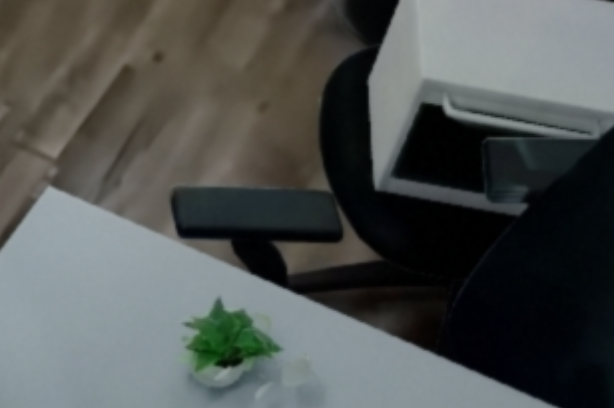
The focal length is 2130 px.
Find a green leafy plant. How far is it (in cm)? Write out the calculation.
Location: (212, 365)
Edges: (209, 312), (241, 372)
Size in pixels = √((241 − 209)² + (372 − 312)²) = 68 px
True size ≈ 8.6 cm
Distance = focal length × true size / size in pixels = 2130 × 8.6 / 68 = 269.4 cm
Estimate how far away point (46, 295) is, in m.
2.708
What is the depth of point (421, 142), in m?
3.215
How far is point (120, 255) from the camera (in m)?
2.771
